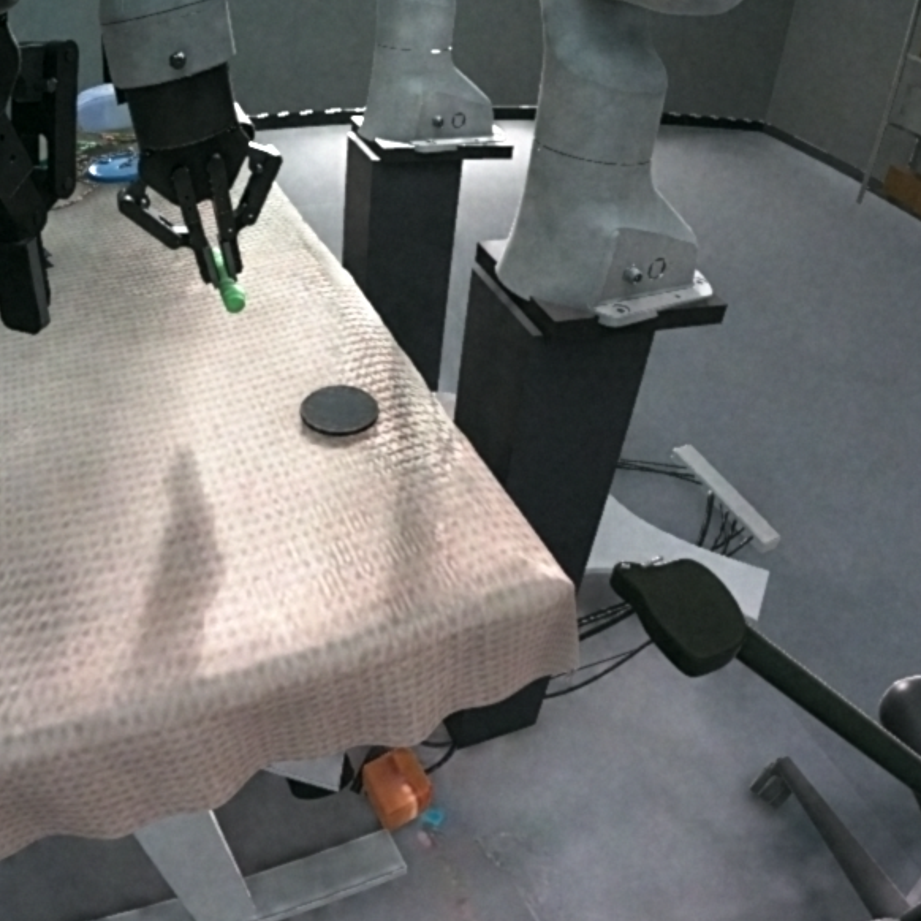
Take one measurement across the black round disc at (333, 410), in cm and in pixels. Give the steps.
Real size ~ 5.9 cm
Edge pixels: (299, 410), (379, 410)
Size in pixels = 379 - 299 = 80 px
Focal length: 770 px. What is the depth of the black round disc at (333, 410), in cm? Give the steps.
Distance from the camera = focal length * real size / size in pixels = 770 * 5.9 / 80 = 56.8 cm
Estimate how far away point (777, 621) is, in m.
1.434
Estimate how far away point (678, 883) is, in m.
0.992
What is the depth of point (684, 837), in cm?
105.5
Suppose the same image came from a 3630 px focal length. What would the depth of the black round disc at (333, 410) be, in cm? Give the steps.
Distance from the camera = focal length * real size / size in pixels = 3630 * 5.9 / 80 = 267.7 cm
